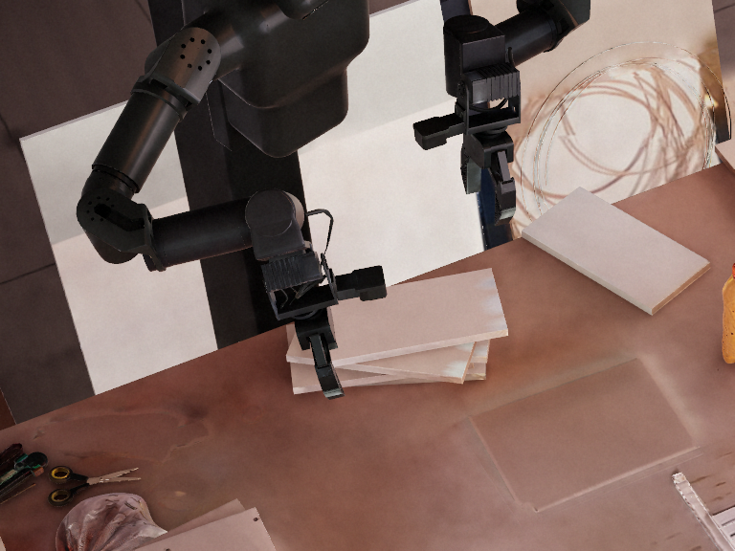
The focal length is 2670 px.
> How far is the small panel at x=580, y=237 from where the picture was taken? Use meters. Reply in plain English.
In camera coordinates, the small panel at x=580, y=237 has a depth of 4.54 m.
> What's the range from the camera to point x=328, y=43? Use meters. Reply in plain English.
Measured from the camera, point x=328, y=43 is 4.32 m away.
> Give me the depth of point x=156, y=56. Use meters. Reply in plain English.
The z-distance from the camera to point x=156, y=56 is 4.19 m.
